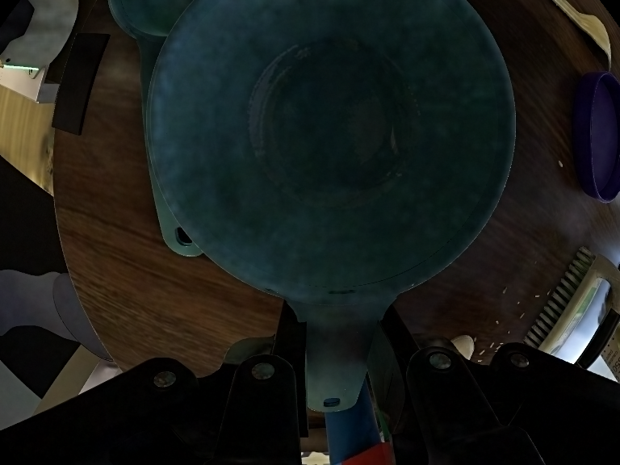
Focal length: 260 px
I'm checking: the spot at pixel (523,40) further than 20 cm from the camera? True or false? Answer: False
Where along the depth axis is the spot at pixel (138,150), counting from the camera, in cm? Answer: 8.9
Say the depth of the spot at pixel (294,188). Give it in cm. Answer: 8.0
